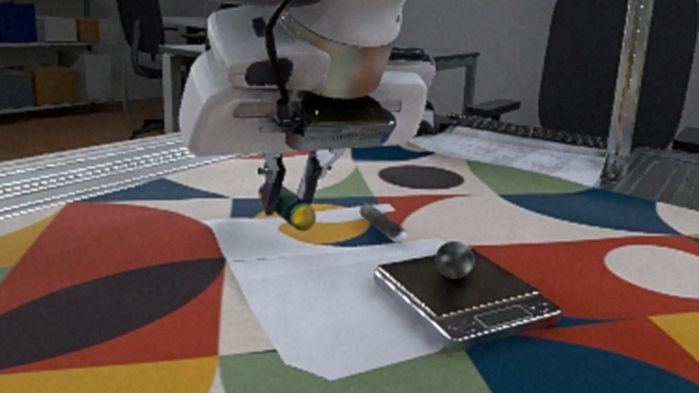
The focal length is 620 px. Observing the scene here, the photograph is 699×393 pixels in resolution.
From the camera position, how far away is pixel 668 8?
1704 mm

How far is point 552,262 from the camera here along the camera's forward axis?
58.2cm

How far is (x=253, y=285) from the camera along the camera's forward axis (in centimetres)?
51.8

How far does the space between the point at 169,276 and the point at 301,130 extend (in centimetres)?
18.4

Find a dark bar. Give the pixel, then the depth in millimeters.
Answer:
(367,208), 664 millimeters

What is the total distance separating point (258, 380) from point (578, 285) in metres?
0.293

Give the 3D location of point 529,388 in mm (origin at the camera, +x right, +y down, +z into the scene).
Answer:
(117, 124, 392)

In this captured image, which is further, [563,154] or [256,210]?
[563,154]

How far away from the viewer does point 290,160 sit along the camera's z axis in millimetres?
907

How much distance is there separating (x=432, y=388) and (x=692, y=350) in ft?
0.669

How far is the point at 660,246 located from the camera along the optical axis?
62.3cm

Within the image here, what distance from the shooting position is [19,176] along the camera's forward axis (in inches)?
31.50

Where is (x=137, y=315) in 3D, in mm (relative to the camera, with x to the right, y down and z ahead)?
(-150, 85, 481)

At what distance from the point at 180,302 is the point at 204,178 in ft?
1.075

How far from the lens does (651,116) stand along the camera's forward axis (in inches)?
69.26

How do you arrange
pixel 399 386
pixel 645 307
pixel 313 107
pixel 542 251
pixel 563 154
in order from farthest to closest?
1. pixel 563 154
2. pixel 542 251
3. pixel 645 307
4. pixel 313 107
5. pixel 399 386

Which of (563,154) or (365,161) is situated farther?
(563,154)

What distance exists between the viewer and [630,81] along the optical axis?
852 mm
